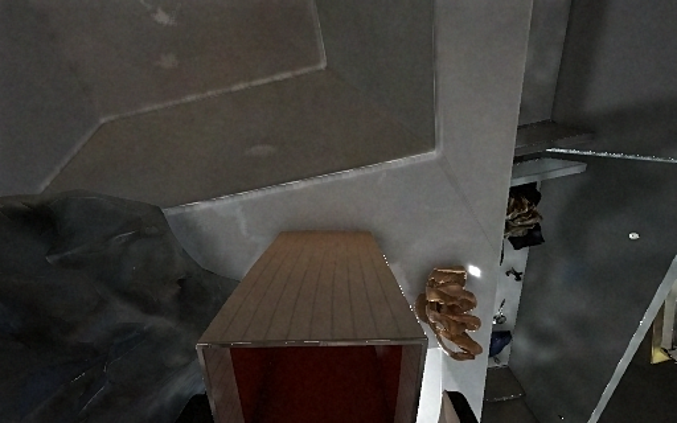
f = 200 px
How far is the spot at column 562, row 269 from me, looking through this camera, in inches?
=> 16 inches
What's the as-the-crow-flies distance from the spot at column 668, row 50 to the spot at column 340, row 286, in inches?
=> 18 inches
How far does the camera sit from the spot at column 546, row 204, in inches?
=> 16 inches
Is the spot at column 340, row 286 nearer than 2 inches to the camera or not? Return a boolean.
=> false
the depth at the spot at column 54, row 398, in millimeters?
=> 83 millimeters
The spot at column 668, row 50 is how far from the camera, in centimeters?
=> 23 centimeters
